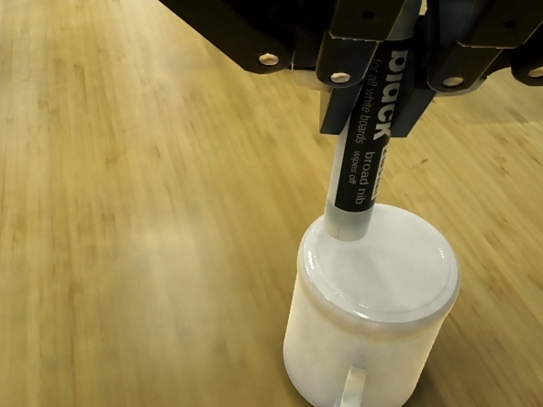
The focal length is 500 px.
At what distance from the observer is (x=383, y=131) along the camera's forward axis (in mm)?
158

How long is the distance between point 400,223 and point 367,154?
0.215 feet

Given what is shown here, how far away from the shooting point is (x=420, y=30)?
135 millimetres

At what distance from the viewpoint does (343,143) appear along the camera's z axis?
0.164 m

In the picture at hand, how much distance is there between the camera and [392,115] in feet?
0.510

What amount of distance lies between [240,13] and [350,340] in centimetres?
13.5

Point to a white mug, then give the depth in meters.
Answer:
(337, 313), 0.187 meters

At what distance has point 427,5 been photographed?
132 millimetres

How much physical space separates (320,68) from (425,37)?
0.103ft

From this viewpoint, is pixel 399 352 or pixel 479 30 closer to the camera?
pixel 479 30

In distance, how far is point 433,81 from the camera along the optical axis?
0.124 m

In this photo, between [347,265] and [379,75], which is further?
[347,265]

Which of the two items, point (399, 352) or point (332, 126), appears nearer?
point (332, 126)

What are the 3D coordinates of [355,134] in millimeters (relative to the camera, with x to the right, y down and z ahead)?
(27, -22, 159)

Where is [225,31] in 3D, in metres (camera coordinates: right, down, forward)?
(-0.010, -0.037, 0.108)

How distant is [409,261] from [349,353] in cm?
4.5

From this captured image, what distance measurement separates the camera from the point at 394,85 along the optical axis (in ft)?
0.482

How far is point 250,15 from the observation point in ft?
0.348
